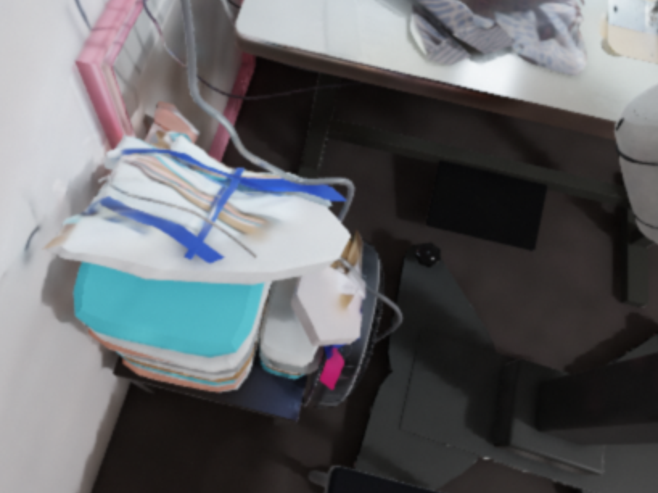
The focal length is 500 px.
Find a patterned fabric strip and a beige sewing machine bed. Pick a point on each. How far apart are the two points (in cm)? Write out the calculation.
Patterned fabric strip: at (459, 15), depth ≈ 68.2 cm
Beige sewing machine bed: at (631, 8), depth ≈ 72.6 cm
Offset in the image plane ≈ 27.0 cm
Depth offset = 72.6 - 68.2 = 4.4 cm
Straight-line distance = sqrt(offset in the image plane^2 + depth offset^2) = sqrt(27.0^2 + 4.4^2) = 27.4 cm
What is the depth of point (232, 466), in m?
1.192
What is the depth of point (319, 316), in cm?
71.2
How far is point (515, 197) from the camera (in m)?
1.357
